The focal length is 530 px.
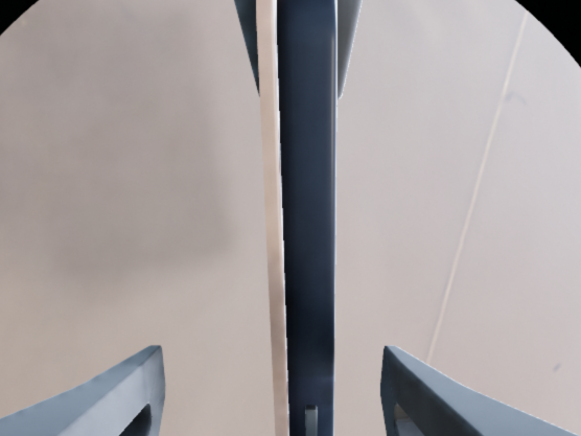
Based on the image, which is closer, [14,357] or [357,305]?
[14,357]

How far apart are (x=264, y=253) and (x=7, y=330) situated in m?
0.19

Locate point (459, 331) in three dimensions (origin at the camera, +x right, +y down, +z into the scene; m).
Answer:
(0.166, 0.112, 0.526)

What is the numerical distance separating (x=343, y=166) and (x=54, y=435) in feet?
1.27

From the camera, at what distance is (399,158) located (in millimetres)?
470

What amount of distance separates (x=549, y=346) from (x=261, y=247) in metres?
0.37

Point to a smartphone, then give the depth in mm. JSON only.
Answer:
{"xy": [309, 326], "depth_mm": 120}

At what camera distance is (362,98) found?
0.45 metres

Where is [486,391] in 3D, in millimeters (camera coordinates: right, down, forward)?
(204, 180, 554)

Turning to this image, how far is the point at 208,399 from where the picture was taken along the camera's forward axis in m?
0.41

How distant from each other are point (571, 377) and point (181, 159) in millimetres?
517

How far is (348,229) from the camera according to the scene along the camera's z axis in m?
0.45

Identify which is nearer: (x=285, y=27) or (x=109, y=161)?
(x=285, y=27)

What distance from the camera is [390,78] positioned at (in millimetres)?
457

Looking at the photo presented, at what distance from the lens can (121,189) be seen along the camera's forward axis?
1.196 ft

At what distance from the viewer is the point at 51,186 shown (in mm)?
344

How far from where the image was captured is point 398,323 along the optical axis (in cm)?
49.0

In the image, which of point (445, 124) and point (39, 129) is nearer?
point (39, 129)
